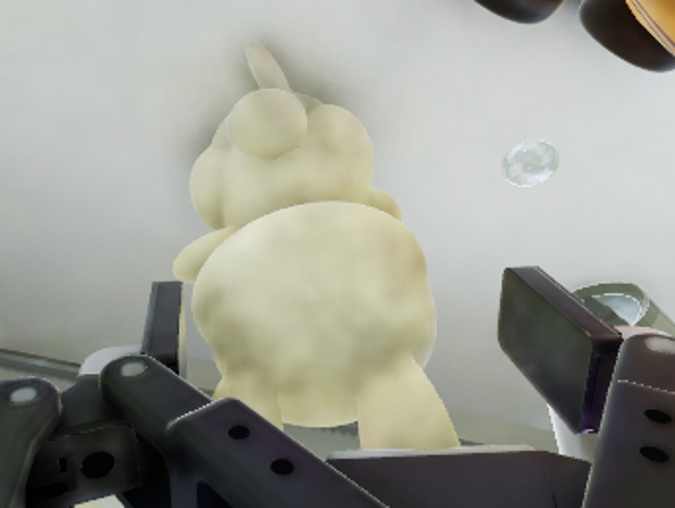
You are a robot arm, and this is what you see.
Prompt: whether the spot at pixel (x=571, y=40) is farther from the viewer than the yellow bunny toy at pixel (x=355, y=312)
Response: yes

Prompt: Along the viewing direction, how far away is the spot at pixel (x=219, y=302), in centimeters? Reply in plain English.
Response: The spot at pixel (x=219, y=302) has a depth from the camera of 15.8 centimeters.

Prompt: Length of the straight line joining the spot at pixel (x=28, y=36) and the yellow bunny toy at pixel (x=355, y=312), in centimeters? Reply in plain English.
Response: The actual distance between the spot at pixel (x=28, y=36) and the yellow bunny toy at pixel (x=355, y=312) is close to 12.0 centimeters.

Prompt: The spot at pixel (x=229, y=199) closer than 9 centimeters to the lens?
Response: no

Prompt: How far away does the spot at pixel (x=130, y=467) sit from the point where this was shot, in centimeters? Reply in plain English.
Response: The distance from the camera to the spot at pixel (x=130, y=467) is 11.1 centimeters.

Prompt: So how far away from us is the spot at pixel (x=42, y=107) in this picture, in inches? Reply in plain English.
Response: From the viewpoint of this photo, the spot at pixel (x=42, y=107) is 7.5 inches away.

